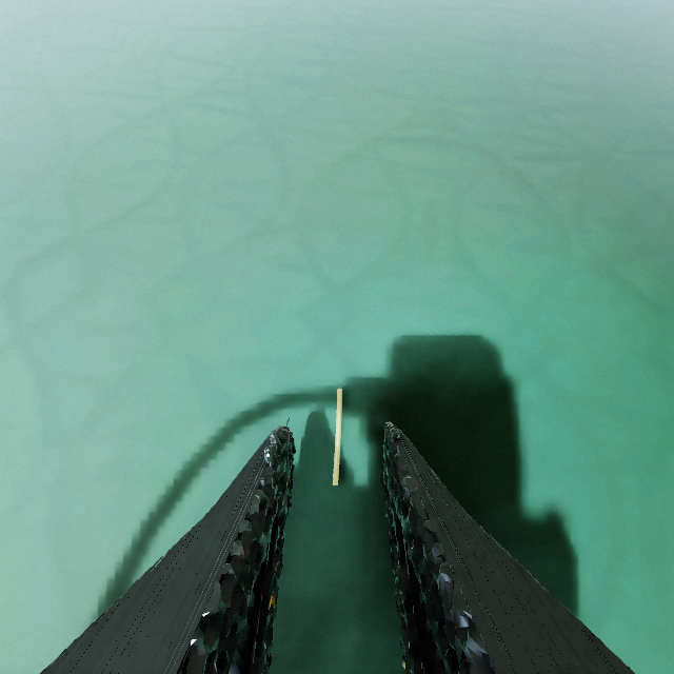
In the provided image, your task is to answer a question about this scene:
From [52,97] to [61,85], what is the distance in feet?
0.039

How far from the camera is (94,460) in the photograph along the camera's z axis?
0.363ft

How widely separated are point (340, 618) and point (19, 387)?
14.5cm

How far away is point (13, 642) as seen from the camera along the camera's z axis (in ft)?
0.300

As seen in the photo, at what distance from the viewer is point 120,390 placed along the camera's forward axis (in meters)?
0.120

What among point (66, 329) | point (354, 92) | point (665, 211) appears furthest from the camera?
point (354, 92)

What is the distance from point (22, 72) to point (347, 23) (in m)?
0.220

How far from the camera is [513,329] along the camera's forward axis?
5.24 inches

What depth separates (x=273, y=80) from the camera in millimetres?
198

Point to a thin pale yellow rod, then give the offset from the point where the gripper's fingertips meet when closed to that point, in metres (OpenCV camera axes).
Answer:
(340, 392), offset (0.001, -0.009, 0.028)

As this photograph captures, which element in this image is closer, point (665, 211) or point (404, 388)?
point (404, 388)

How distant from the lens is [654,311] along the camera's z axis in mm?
138

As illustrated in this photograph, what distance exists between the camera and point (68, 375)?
122 millimetres

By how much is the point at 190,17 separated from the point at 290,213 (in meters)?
0.204

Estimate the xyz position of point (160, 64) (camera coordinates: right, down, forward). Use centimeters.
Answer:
(-11.7, -18.0, 20.2)

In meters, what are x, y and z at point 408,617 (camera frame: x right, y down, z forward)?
(0.015, 0.058, 0.063)

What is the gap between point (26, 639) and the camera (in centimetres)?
9.2

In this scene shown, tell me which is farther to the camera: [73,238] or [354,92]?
[354,92]
